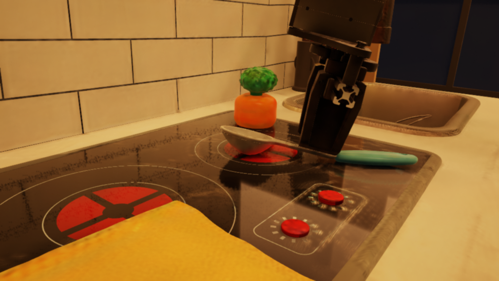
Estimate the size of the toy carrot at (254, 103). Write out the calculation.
Actual span ≈ 5.1 cm
Edges: (254, 128), (256, 66)
Span in pixels = √((256 − 254)² + (128 − 66)²) = 62 px
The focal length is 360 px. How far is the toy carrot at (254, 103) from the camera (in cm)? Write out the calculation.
Depth = focal length × actual span / span in pixels = 360 × 5.1 / 62 = 29.6 cm
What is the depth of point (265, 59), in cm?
46.0
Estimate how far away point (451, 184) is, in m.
0.22
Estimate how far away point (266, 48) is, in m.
0.46
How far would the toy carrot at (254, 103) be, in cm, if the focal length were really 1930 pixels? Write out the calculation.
Depth = focal length × actual span / span in pixels = 1930 × 5.1 / 62 = 158.8 cm
